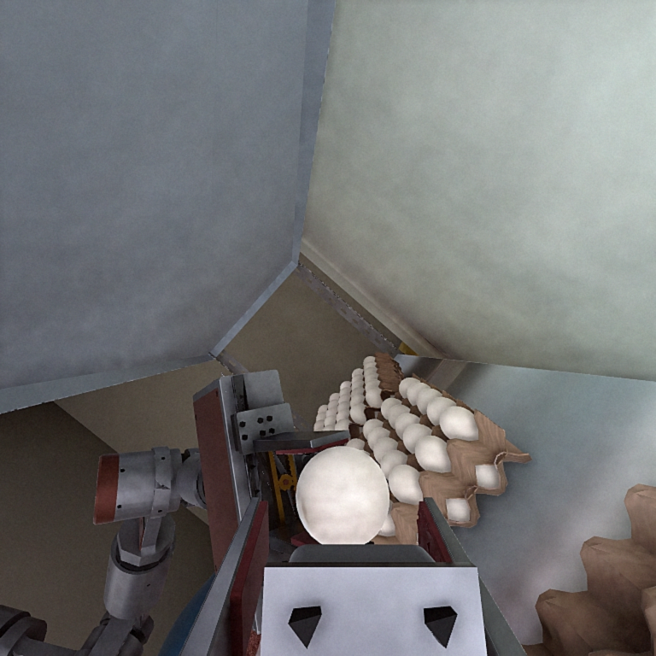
| side shift to align with the egg trays at x=466, y=509 | Right 15 cm. |
| side shift to align with the spot at x=87, y=231 | Left 18 cm. |
| side shift to align with the spot at x=255, y=49 | Left 6 cm. |
| side shift to align with the spot at x=237, y=453 | Left 6 cm. |
| the egg trays at x=466, y=509 offset from fingertips along pointing direction | 24 cm. |
